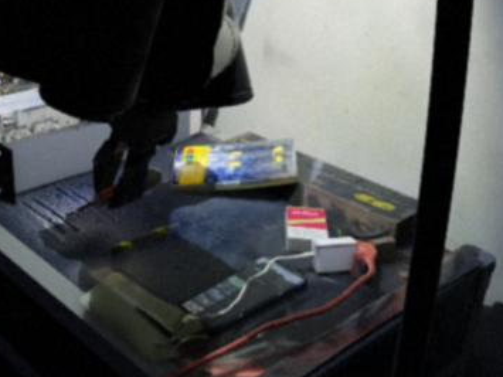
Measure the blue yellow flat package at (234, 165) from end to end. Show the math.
Actual span ≈ 19.6 cm
Opposite edges: (173, 171), (295, 160)
Apparent span = √((295 − 173)² + (171 − 160)²) = 122 px
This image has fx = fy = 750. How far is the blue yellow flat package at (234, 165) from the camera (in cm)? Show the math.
Distance = focal length × actual span ÷ apparent span = 750 × 19.6 ÷ 122 = 120.5 cm
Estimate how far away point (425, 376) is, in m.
1.049
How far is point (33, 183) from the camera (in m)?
1.150
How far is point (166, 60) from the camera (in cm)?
64.3
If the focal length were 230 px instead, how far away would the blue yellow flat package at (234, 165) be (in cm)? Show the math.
Distance = focal length × actual span ÷ apparent span = 230 × 19.6 ÷ 122 = 37.0 cm
